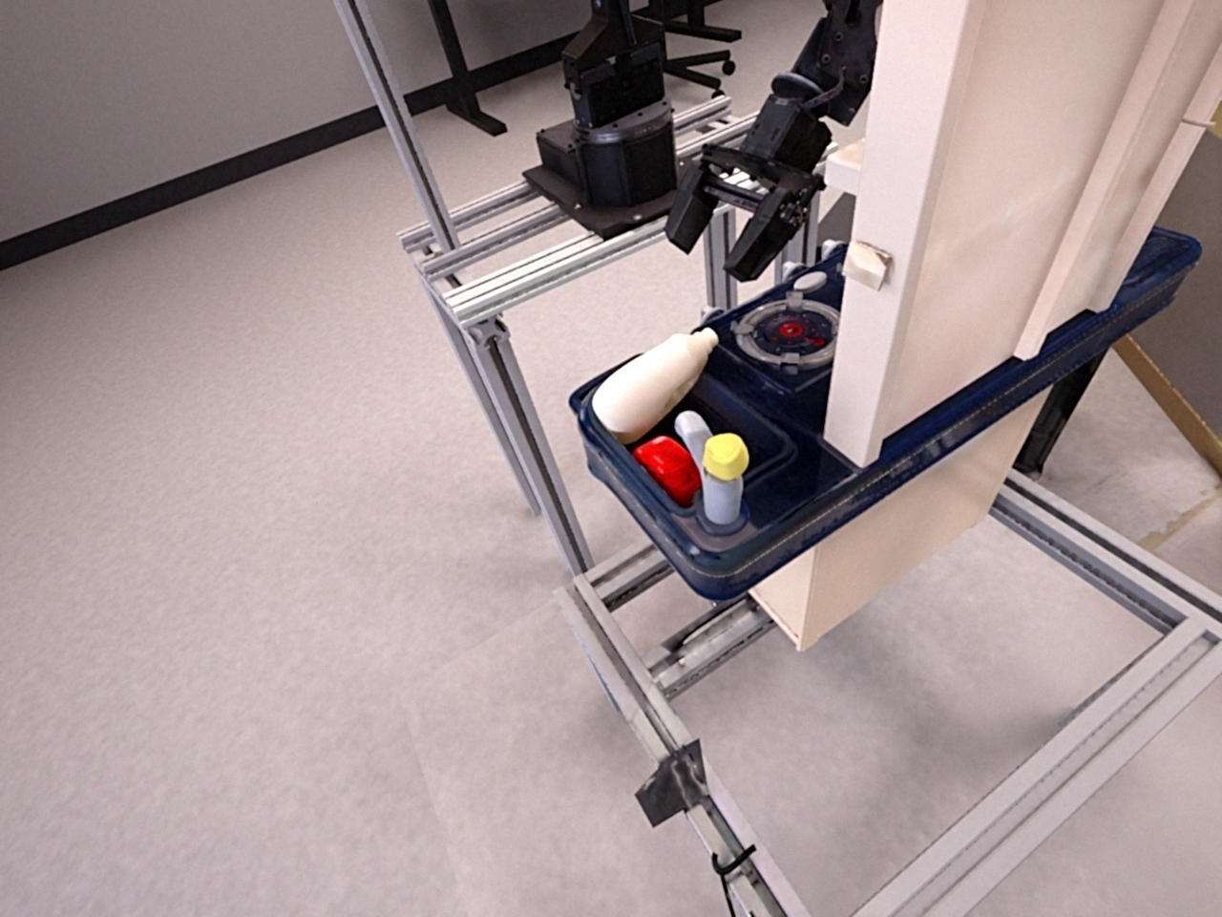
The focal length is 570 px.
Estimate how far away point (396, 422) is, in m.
1.305
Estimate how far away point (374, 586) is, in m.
1.010
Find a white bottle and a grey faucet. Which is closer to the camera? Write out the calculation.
White bottle: pixel (642, 392), depth ≈ 38.4 cm
Grey faucet: pixel (724, 457), depth ≈ 29.4 cm
Depths: 29.4 < 38.4
Closer: grey faucet
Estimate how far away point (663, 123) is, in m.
0.546
